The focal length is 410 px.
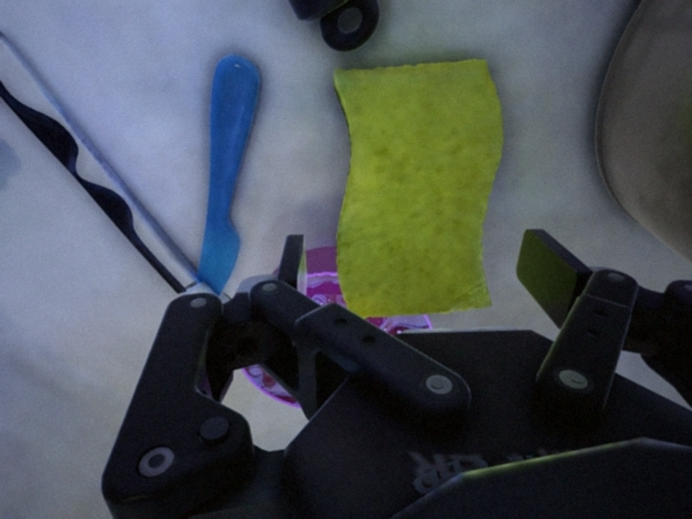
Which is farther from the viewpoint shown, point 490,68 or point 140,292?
point 140,292

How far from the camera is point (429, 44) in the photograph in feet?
0.644

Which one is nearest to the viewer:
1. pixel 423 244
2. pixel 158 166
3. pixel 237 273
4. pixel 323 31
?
pixel 323 31

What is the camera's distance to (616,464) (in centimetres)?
4.1

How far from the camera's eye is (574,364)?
0.081m

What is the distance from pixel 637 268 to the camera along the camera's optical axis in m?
0.274

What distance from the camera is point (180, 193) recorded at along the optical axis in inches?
9.49

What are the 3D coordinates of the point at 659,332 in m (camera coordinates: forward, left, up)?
(0.116, -0.088, -0.020)

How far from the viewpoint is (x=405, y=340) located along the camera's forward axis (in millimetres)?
99

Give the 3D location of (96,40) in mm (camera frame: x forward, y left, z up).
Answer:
(194, 118, 104)

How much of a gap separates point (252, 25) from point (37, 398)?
306 millimetres

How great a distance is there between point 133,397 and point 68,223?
0.727 feet

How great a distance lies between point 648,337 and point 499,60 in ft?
0.480

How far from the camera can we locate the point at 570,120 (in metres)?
0.218

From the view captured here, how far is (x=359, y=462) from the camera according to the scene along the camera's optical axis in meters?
0.070

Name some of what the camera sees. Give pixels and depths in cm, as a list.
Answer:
- yellow sponge (426, 204): 19.0 cm
- white-handled utensil (34, 110): 20.6 cm
- blue utensil (231, 111): 20.6 cm

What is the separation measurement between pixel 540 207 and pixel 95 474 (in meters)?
0.382

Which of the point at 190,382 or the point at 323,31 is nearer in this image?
the point at 190,382
